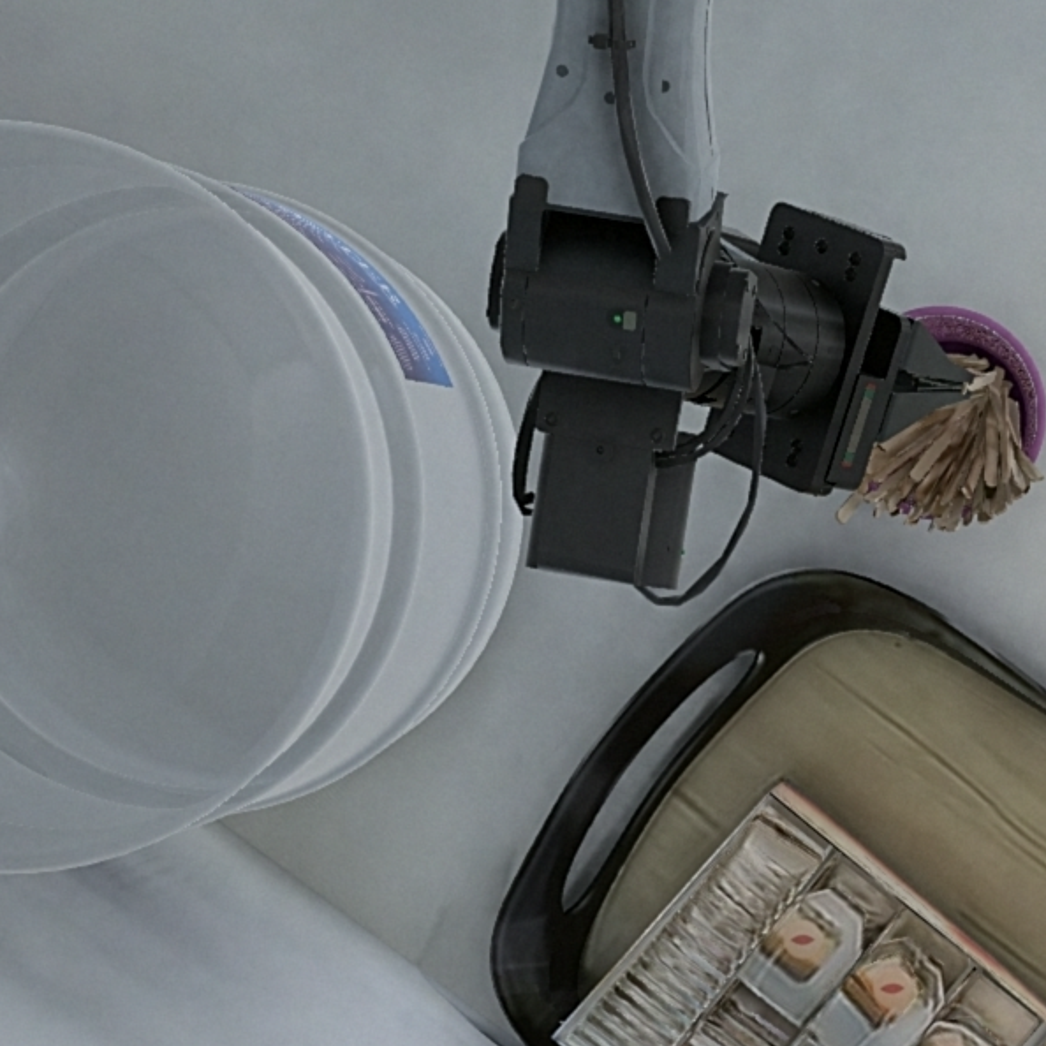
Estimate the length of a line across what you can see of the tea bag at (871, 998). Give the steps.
Actual span ≈ 4.1 cm
Edge pixels: (845, 978), (919, 1035)
Span in the image = sqrt((919 - 845)^2 + (1035 - 978)^2) = 93 px
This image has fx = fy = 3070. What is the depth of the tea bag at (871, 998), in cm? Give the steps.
Depth = focal length * actual span / span in the image = 3070 * 4.1 / 93 = 135.3 cm
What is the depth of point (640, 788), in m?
1.433
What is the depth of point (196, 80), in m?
1.415
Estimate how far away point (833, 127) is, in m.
1.404
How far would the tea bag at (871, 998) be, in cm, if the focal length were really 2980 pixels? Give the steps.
Depth = focal length * actual span / span in the image = 2980 * 4.1 / 93 = 131.4 cm
